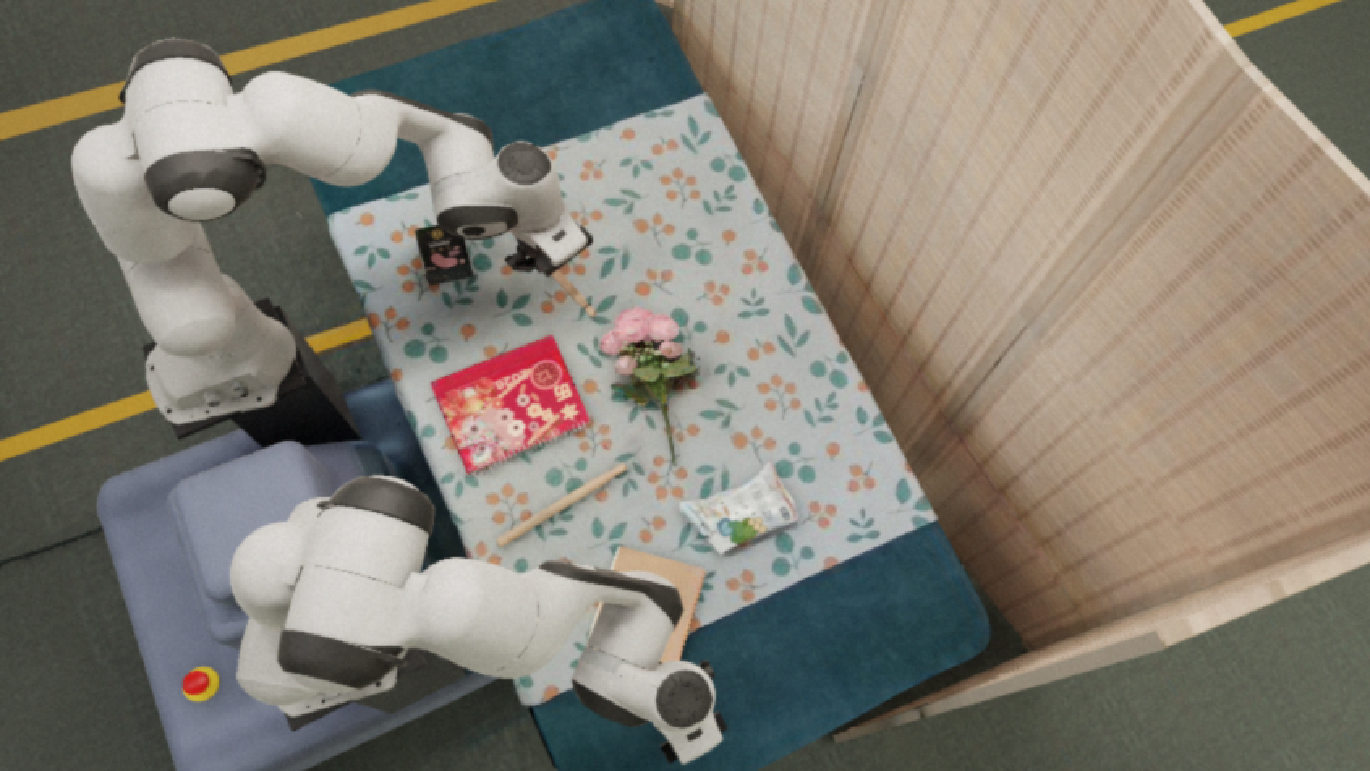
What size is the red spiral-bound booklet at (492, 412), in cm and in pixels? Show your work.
Physical size ≈ 21.5 cm
Edge pixels: (448, 430), (573, 379)
Size in pixels = √((573 - 448)² + (430 - 379)²) = 135 px
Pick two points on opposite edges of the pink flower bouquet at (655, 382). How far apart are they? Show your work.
Physical size ≈ 13.3 cm
Edge pixels: (633, 401), (694, 351)
Size in pixels = √((694 - 633)² + (401 - 351)²) = 79 px
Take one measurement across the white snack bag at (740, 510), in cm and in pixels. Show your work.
Physical size ≈ 15.8 cm
Edge pixels: (698, 531), (785, 488)
Size in pixels = √((785 - 698)² + (531 - 488)²) = 97 px
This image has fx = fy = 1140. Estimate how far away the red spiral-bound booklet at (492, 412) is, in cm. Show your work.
Distance from the camera = focal length × physical size / size in pixels = 1140 × 21.5 / 135 = 181.6 cm
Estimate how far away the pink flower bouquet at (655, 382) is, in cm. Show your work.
Distance from the camera = focal length × physical size / size in pixels = 1140 × 13.3 / 79 = 191.9 cm
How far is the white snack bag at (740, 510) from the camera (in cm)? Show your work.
Distance from the camera = focal length × physical size / size in pixels = 1140 × 15.8 / 97 = 185.7 cm
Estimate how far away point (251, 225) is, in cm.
273.6
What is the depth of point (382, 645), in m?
1.129
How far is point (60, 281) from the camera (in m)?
2.623
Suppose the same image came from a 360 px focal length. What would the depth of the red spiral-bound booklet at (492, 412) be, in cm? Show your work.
Distance from the camera = focal length × physical size / size in pixels = 360 × 21.5 / 135 = 57.3 cm
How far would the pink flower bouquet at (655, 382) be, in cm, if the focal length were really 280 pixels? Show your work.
Distance from the camera = focal length × physical size / size in pixels = 280 × 13.3 / 79 = 47.1 cm
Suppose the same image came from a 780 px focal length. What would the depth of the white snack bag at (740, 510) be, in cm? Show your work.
Distance from the camera = focal length × physical size / size in pixels = 780 × 15.8 / 97 = 127.1 cm
